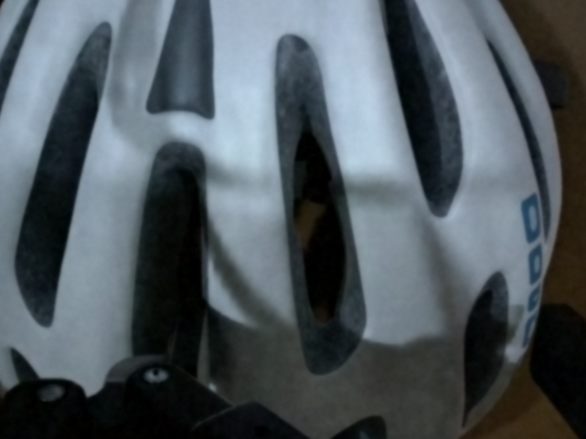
How far left/right must the TCP travel to sit in line with point (302, 165)? Answer in m.

0.011m left

Does point (556, 102) lie closer than 0.06m to the tips of the claw?

no

Relative to the hand, does point (35, 278) fall on the left or right?

left

Along the approach direction, how far must the gripper still advance to reach point (35, 278)? Answer in m.

about 0.005m

In the direction the gripper is pointing, how far off is point (302, 165)? Answer in m.

about 0.088m

